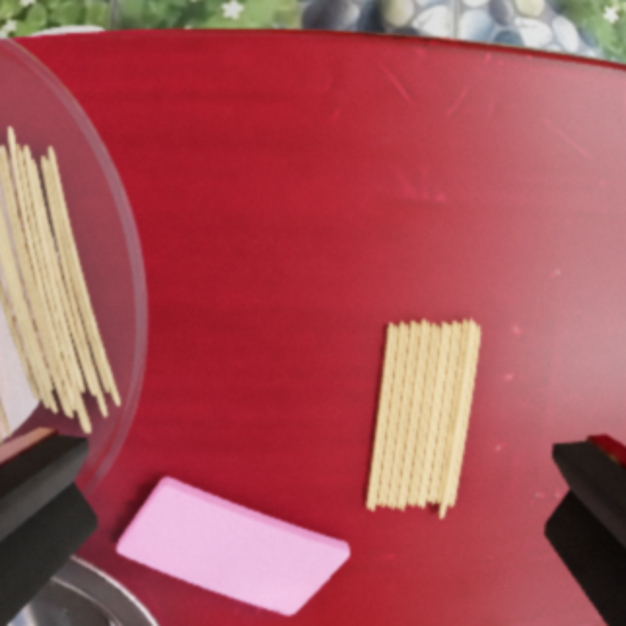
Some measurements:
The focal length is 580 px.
(1) What is the true 3D distance from the pink eraser at 259,558 to the spot at pixel 127,605?
Solution: about 4.1 centimeters
(2) What is the true 3D distance from the spot at pixel 65,444 to the spot at pixel 599,525?
Solution: about 9.9 centimeters
(3) What is the true 3D distance from the spot at pixel 452,337 to the spot at pixel 568,516?
Solution: about 6.5 centimeters
(4) What is the true 3D distance from the spot at pixel 34,584 to the spot at pixel 578,562?
Solution: about 9.2 centimeters
(5) farther from camera: the pink eraser at 259,558 or the spot at pixel 65,444?
Solution: the pink eraser at 259,558
(6) Please compare the spot at pixel 127,605 and the spot at pixel 568,516 and say which is nearer to the camera.
Solution: the spot at pixel 568,516
(7) How far off is the spot at pixel 578,562 from whoever took this picture?
Solution: about 8.7 centimeters
